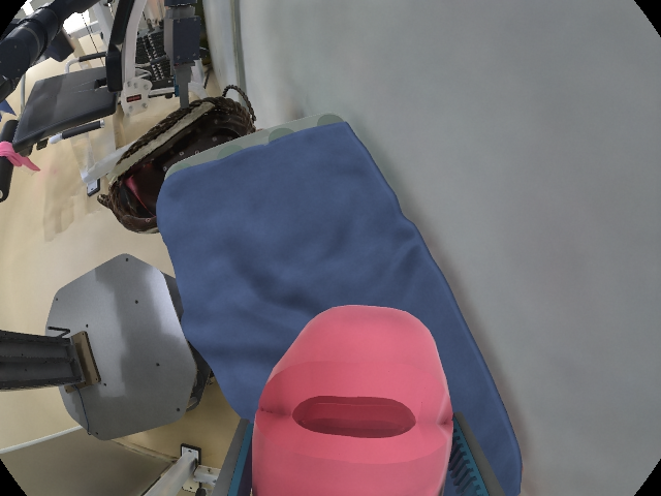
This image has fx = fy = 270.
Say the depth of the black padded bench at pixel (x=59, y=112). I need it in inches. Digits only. 22.7
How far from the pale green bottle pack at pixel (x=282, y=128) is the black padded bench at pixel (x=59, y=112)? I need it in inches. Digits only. 44.4
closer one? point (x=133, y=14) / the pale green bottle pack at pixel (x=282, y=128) pale green bottle pack at pixel (x=282, y=128)
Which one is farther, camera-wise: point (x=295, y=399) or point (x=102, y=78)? point (x=102, y=78)
